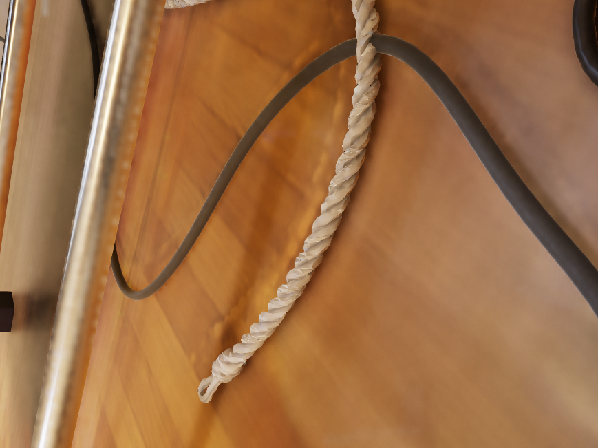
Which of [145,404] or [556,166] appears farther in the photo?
[145,404]

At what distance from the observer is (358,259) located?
279mm

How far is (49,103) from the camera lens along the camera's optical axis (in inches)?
35.06

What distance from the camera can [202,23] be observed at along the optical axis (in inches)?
17.60

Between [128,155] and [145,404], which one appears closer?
[128,155]

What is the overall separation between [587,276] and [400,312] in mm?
88

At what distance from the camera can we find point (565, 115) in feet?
0.649

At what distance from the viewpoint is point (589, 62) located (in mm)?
184

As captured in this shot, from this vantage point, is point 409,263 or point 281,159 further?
point 281,159

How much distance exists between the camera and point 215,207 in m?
0.402

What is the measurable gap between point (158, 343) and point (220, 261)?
0.392ft

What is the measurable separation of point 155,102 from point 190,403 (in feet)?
0.823

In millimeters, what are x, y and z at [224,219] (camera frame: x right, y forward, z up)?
(-48, 395, 3)

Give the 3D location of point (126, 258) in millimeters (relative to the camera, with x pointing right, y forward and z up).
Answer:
(-155, 552, -31)

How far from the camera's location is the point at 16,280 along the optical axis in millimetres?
1028

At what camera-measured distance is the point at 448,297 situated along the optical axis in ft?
0.763

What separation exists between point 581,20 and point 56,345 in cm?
23.8
